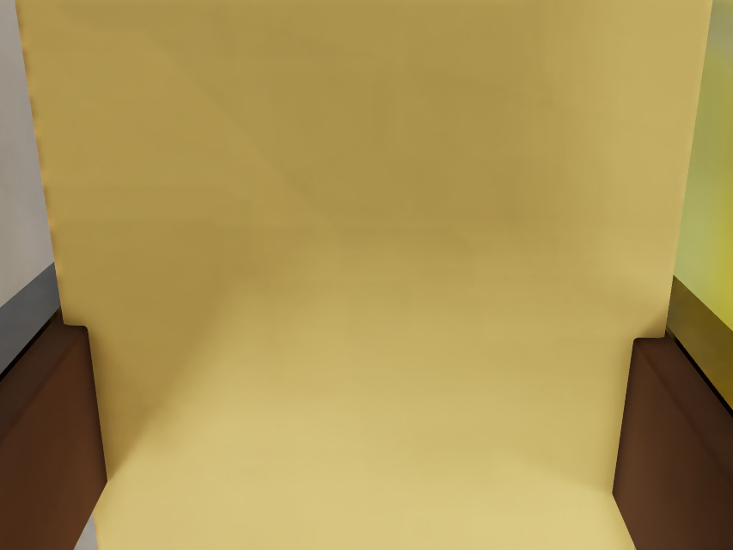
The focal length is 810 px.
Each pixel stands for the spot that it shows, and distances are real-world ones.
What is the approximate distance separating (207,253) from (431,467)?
0.026 m

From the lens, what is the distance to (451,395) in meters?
0.066

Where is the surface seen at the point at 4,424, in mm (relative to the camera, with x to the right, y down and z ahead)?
(-23, 9, 52)

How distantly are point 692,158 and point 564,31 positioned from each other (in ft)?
0.189

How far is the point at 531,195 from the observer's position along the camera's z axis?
0.060 meters

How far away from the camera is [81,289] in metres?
0.064

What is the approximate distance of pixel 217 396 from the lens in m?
0.067

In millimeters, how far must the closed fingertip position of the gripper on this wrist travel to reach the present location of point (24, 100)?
89

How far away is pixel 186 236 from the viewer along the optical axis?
6.2 centimetres

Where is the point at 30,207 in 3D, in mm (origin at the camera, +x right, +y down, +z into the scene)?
(-62, -13, 152)

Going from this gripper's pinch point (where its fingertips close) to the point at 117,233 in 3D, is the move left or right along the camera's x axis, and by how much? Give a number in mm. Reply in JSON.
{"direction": "left", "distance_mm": 19}

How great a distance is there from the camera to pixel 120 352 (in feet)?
0.217

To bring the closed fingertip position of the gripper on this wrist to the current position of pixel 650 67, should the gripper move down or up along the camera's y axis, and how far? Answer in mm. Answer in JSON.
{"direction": "up", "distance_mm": 18}

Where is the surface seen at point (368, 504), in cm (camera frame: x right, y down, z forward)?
(0.0, 2.0, 7.1)

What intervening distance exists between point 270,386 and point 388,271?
0.014m

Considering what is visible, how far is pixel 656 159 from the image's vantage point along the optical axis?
59mm

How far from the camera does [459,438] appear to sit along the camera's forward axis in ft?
0.222

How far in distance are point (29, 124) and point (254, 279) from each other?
0.334 ft

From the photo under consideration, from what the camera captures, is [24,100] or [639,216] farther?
[24,100]

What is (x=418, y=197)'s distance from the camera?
6.0cm

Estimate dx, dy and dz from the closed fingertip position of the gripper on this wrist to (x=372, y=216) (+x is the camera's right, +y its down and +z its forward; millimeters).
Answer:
(1, -8, -26)

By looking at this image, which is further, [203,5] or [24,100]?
[24,100]

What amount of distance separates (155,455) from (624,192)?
4.4 centimetres

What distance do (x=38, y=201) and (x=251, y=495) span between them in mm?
103
